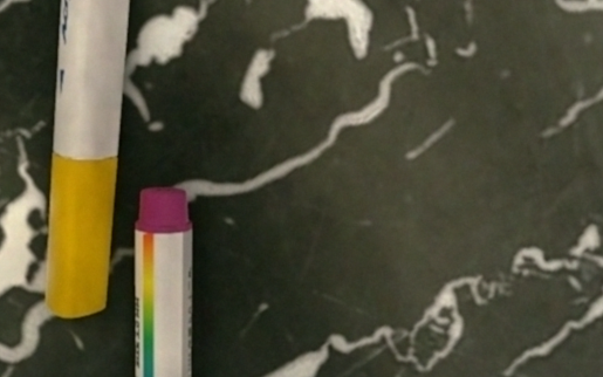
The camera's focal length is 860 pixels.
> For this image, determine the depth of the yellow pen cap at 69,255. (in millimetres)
156 mm
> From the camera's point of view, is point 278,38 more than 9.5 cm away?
yep
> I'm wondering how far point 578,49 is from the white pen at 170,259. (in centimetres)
8.9 cm
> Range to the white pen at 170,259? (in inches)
6.2 in
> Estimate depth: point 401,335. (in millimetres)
177 mm
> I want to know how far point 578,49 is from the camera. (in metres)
0.173 m
